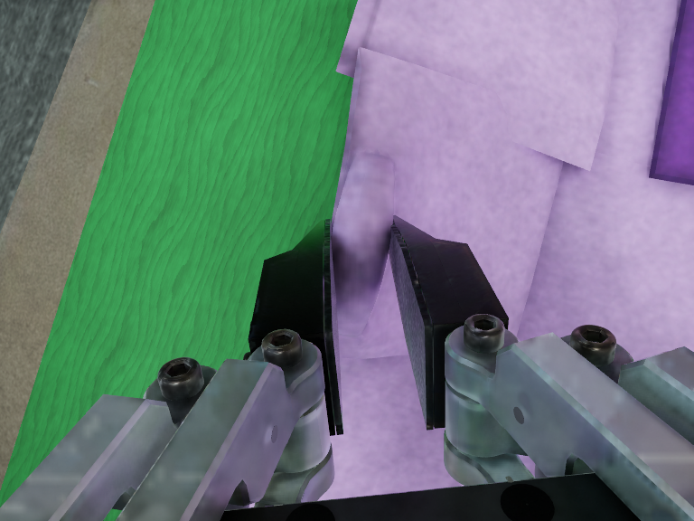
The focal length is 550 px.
For the log: distance between point (632,243) and point (393,40)? Use centimeters. Number only.
9.7
For the log: distance between point (554,278) and point (465,82)? Use centimeters. Number only.
6.8
For the log: distance between point (478,162) and point (529,47)? Use centimeters. Number only.
4.1
i need the depth for point (393,40)
Use centimeters. Number only.
16.1
camera to point (554,278) distance pls
Use centimeters. Number only.
17.9
